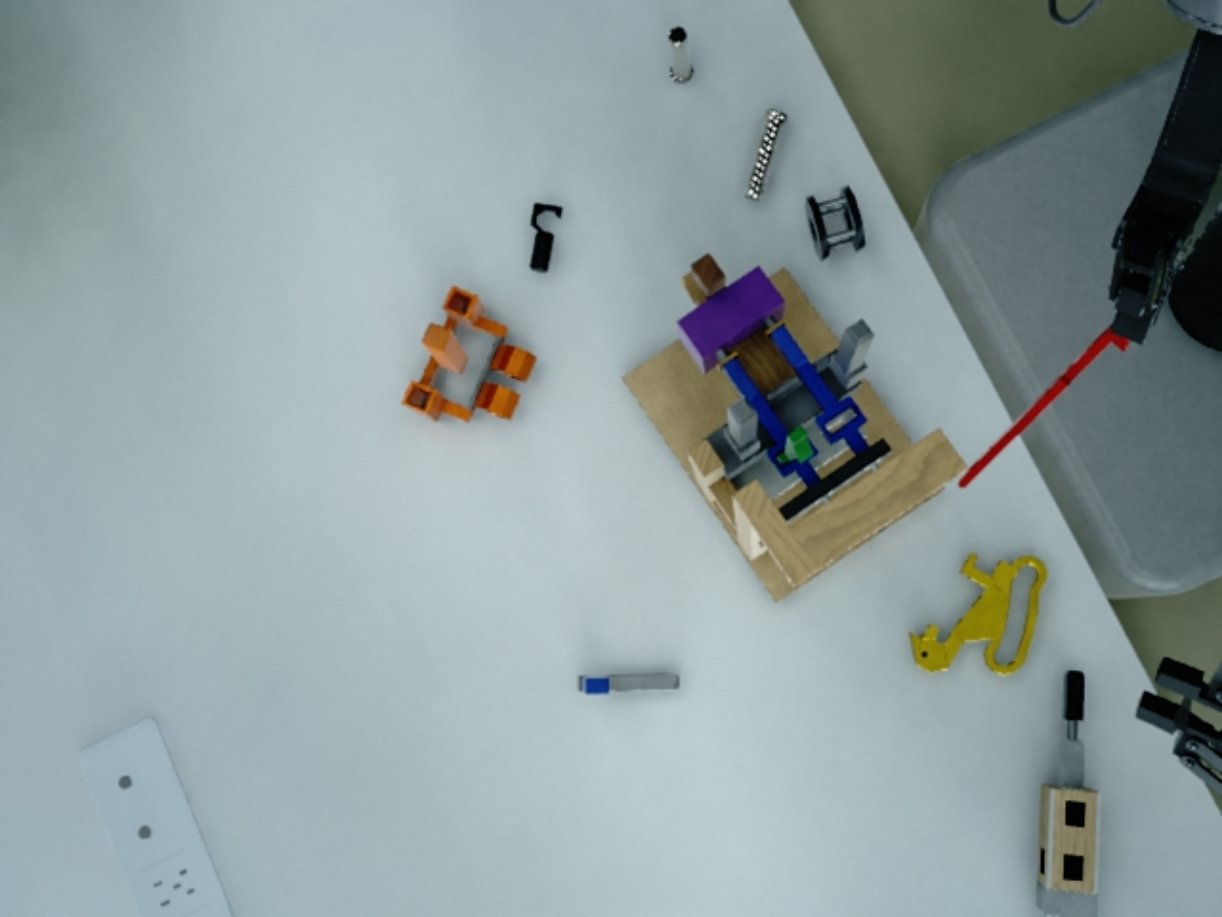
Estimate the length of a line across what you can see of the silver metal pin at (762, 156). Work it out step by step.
Real size ~ 5.9 cm
Endpoints: (748, 198), (778, 110)
Size in pixels = sqrt((778 - 748)**2 + (198 - 110)**2) = 93 px
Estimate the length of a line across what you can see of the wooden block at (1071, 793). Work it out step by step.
Real size ~ 3.4 cm
Endpoints: (1040, 792), (1101, 795)
Size in pixels = sqrt((1101 - 1040)**2 + (795 - 792)**2) = 61 px
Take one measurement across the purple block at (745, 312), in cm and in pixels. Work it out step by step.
Real size ~ 5.7 cm
Endpoints: (688, 351), (778, 291)
Size in pixels = sqrt((778 - 688)**2 + (351 - 291)**2) = 108 px
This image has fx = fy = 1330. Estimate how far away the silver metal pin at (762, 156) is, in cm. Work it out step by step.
Depth = focal length * real size / size in pixels = 1330 * 5.9 / 93 = 84.4 cm
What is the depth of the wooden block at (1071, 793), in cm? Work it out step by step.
Depth = focal length * real size / size in pixels = 1330 * 3.4 / 61 = 74.1 cm
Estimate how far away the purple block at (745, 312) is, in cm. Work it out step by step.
Depth = focal length * real size / size in pixels = 1330 * 5.7 / 108 = 70.2 cm
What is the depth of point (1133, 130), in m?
1.32
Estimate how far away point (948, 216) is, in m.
1.33
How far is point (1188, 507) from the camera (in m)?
1.27
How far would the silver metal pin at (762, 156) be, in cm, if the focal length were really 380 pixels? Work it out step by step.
Depth = focal length * real size / size in pixels = 380 * 5.9 / 93 = 24.1 cm
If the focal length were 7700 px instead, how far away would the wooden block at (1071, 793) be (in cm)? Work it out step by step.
Depth = focal length * real size / size in pixels = 7700 * 3.4 / 61 = 429.2 cm
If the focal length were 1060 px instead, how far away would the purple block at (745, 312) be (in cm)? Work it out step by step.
Depth = focal length * real size / size in pixels = 1060 * 5.7 / 108 = 55.9 cm
